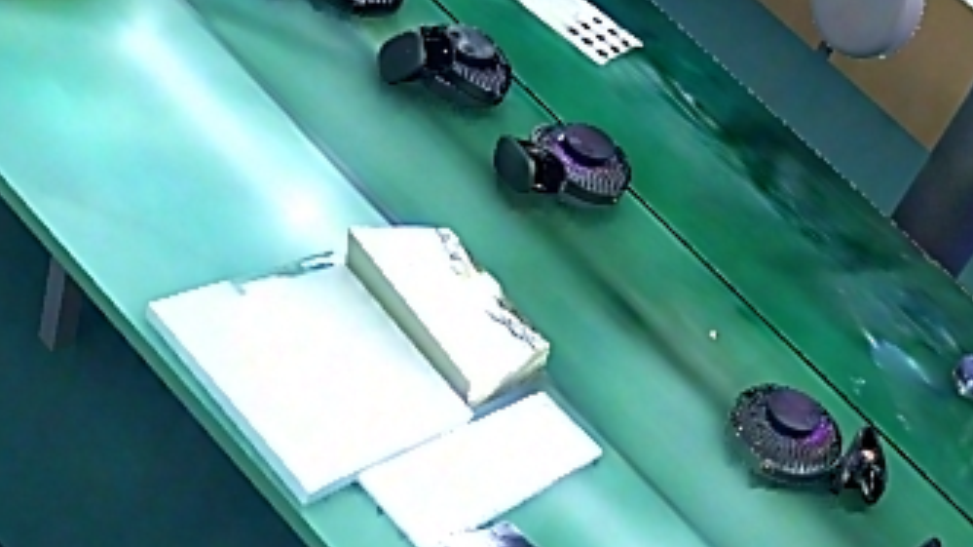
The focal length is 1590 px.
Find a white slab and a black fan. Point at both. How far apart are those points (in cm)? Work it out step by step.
White slab: pixel (355, 393), depth: about 180.0 cm
Black fan: pixel (413, 54), depth: about 217.3 cm
Difference in the image plane: about 49.0 cm
Depth difference = 217.3 - 180.0 = 37.3 cm
Straight-line distance = sqrt(difference in the image plane^2 + depth difference^2) = sqrt(49.0^2 + 37.3^2) = 61.6 cm
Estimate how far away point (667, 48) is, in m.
2.607
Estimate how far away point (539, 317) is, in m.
2.058
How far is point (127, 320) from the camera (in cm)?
177.2
